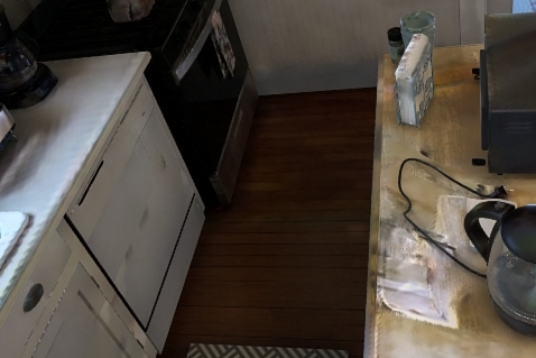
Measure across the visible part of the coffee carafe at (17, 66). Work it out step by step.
Actual span ≈ 12.9 cm
Edge pixels: (1, 48), (29, 79)
Span in pixels = √((29 − 1)² + (79 − 48)²) = 42 px
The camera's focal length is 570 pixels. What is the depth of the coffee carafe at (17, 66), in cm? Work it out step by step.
Depth = focal length × actual span / span in pixels = 570 × 12.9 / 42 = 175.1 cm
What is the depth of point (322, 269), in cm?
224.5
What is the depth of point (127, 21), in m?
2.166
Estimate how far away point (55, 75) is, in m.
1.994
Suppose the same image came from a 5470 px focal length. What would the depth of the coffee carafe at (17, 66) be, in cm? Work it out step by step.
Depth = focal length × actual span / span in pixels = 5470 × 12.9 / 42 = 1680.1 cm
